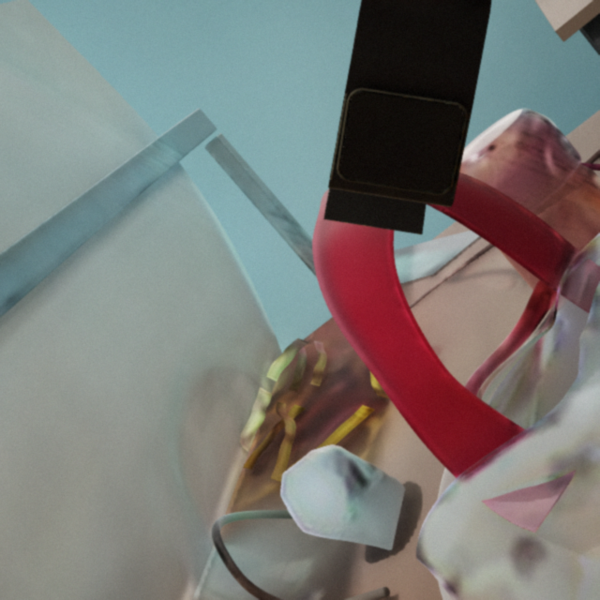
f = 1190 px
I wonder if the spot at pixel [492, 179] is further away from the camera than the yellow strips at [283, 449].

nope

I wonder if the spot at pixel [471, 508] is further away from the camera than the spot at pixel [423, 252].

nope

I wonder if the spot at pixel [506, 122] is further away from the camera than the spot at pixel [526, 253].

yep

